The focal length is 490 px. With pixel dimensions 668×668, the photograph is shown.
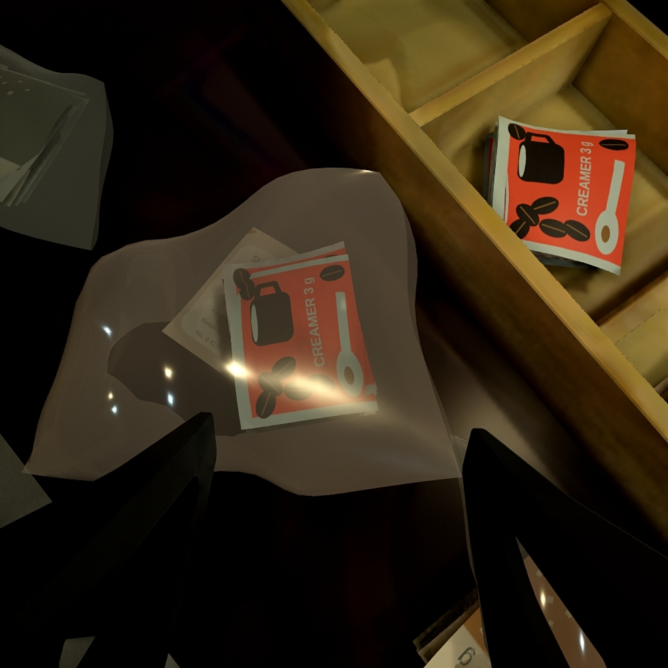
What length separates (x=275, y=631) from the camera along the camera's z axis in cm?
18.2

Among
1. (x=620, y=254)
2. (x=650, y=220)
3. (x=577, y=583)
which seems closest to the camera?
(x=577, y=583)

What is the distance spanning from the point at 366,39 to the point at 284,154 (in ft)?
0.239

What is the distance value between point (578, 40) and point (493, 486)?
8.02 inches

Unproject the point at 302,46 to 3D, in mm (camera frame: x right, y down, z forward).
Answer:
(-14, -125, 213)

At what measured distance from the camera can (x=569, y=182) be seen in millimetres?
196

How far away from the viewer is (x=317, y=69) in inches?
8.39

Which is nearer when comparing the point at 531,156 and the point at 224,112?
the point at 531,156

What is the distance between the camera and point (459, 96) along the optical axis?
0.192m

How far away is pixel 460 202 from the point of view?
17.6 centimetres

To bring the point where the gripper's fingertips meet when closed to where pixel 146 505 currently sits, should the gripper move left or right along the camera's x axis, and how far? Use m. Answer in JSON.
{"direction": "left", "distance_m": 0.032}

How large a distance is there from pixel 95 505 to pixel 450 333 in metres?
0.173

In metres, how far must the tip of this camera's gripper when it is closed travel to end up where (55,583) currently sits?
0.070

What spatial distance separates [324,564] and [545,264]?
155 millimetres

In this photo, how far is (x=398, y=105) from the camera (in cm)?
18.9

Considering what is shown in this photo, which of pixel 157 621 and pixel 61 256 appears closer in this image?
pixel 157 621

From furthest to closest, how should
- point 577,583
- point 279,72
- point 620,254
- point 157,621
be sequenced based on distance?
1. point 279,72
2. point 620,254
3. point 157,621
4. point 577,583

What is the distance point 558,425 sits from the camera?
20.6 cm

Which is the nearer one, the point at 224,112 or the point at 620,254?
the point at 620,254

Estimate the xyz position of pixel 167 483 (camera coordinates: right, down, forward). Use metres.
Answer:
(-0.030, 0.027, 0.087)

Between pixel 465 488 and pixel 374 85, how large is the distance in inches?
6.12

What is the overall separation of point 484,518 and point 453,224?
118 mm

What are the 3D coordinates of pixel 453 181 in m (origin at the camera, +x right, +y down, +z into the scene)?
(0.044, -0.056, 0.179)

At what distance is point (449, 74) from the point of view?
0.243 m

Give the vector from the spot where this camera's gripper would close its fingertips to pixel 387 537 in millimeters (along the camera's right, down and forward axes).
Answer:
(20, 55, 75)

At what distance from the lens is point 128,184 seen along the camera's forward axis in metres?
0.240

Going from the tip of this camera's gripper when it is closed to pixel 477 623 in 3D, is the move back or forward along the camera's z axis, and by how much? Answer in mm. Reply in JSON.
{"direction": "forward", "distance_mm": 47}
